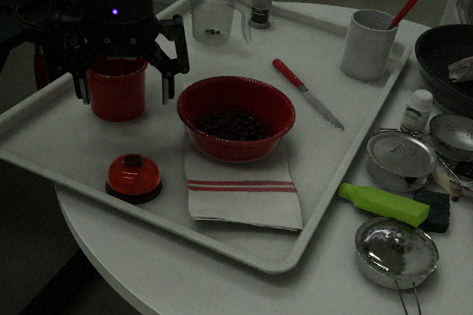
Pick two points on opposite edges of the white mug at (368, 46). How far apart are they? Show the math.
Physical size ≈ 12.3 cm
Opposite edges: (360, 80), (377, 10)
Size in pixels = √((377 − 360)² + (80 − 10)²) = 72 px
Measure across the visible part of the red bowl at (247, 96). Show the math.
Physical size ≈ 15.4 cm
Opposite edges: (180, 119), (295, 119)
Size in pixels = 295 − 180 = 115 px
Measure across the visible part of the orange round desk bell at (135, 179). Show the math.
Physical size ≈ 6.5 cm
Opposite edges: (106, 179), (160, 179)
Size in pixels = 160 − 106 = 54 px
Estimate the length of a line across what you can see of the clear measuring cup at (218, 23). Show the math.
Physical size ≈ 10.4 cm
Opposite edges: (192, 23), (251, 23)
Size in pixels = 251 − 192 = 59 px
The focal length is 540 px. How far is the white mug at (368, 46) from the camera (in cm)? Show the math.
Depth = focal length × physical size / size in pixels = 540 × 12.3 / 72 = 92.2 cm
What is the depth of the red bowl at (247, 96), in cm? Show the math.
Depth = focal length × physical size / size in pixels = 540 × 15.4 / 115 = 72.3 cm
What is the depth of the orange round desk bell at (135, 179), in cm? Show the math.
Depth = focal length × physical size / size in pixels = 540 × 6.5 / 54 = 65.0 cm
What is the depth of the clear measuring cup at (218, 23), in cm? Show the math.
Depth = focal length × physical size / size in pixels = 540 × 10.4 / 59 = 95.2 cm
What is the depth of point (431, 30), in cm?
100.1
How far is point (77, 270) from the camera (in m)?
1.412
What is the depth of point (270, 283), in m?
0.613
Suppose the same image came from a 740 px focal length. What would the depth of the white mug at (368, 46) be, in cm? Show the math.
Depth = focal length × physical size / size in pixels = 740 × 12.3 / 72 = 126.4 cm
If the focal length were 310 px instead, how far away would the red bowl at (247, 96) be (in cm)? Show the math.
Depth = focal length × physical size / size in pixels = 310 × 15.4 / 115 = 41.5 cm
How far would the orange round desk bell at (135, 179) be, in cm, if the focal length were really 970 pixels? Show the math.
Depth = focal length × physical size / size in pixels = 970 × 6.5 / 54 = 116.8 cm
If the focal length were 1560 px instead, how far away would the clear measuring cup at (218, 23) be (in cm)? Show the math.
Depth = focal length × physical size / size in pixels = 1560 × 10.4 / 59 = 275.0 cm
